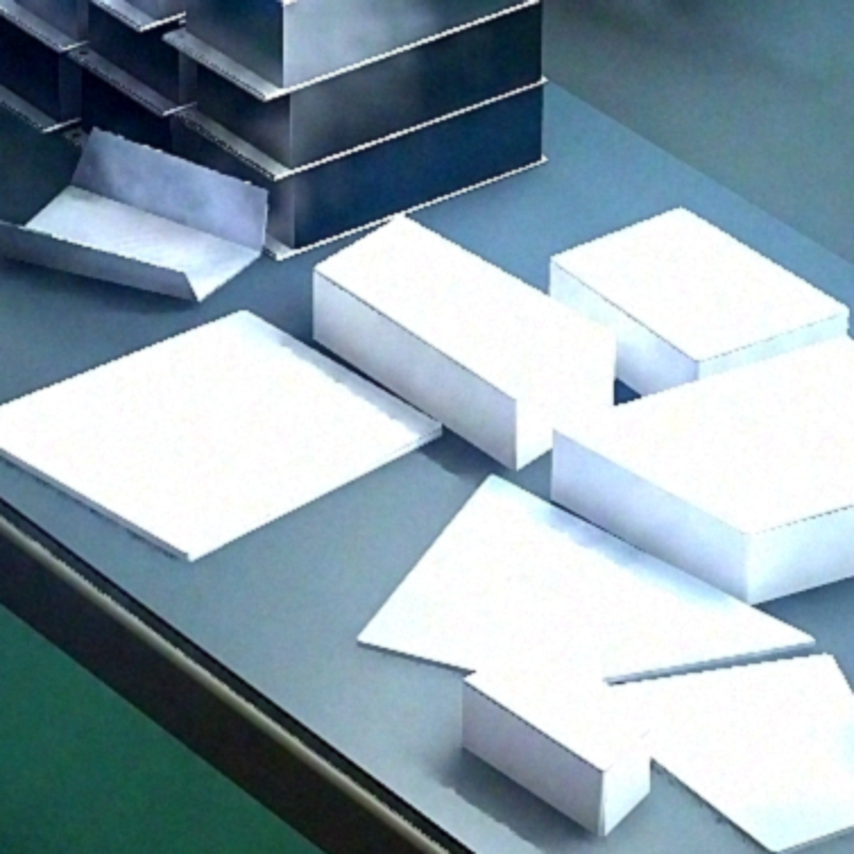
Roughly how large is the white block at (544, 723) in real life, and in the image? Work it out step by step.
Physical size ≈ 5.8 cm
Endpoints: (483, 670), (638, 804)
Size in pixels = sqrt((638 - 483)^2 + (804 - 670)^2) = 205 px
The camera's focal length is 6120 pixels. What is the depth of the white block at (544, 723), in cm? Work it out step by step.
Depth = focal length * physical size / size in pixels = 6120 * 5.8 / 205 = 173.2 cm
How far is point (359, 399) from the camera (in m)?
1.852
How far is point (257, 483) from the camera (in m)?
1.811
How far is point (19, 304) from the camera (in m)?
1.906
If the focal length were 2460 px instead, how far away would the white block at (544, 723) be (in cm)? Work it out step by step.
Depth = focal length * physical size / size in pixels = 2460 * 5.8 / 205 = 69.6 cm
